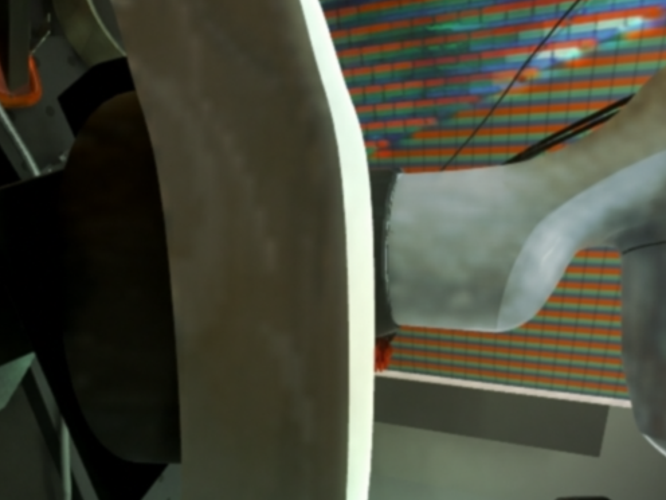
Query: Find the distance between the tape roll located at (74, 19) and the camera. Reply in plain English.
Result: About 267 mm.
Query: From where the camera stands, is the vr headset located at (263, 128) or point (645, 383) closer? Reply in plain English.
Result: The nearer one is the vr headset located at (263, 128).
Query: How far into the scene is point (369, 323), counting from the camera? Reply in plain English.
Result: 87 mm.
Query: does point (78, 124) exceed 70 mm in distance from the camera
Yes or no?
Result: Yes.
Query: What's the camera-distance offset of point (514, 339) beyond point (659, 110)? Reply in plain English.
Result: Point (514, 339) sits 905 mm further back.
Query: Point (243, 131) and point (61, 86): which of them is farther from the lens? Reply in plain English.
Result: I'd go with point (61, 86).
